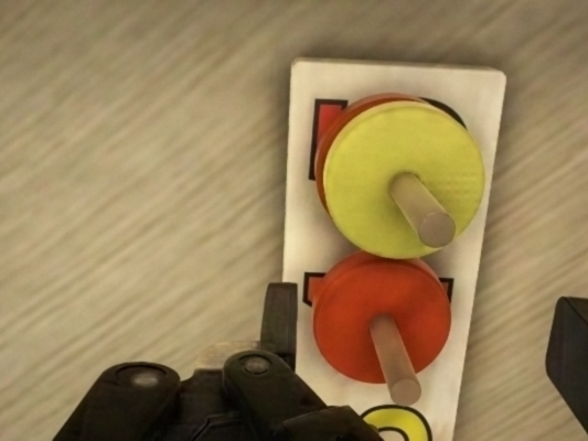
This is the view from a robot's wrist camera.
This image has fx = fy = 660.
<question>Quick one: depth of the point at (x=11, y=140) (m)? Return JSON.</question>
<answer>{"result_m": 0.179}</answer>
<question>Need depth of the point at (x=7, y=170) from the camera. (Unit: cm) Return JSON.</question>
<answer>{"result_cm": 18.2}</answer>
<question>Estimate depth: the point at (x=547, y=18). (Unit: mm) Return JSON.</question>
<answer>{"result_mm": 169}</answer>
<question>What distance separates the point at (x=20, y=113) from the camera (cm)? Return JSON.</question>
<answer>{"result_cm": 17.7}</answer>
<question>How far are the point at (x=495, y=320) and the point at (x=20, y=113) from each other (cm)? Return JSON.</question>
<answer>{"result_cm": 14.8}</answer>
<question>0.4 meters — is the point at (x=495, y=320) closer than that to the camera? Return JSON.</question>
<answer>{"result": true}</answer>
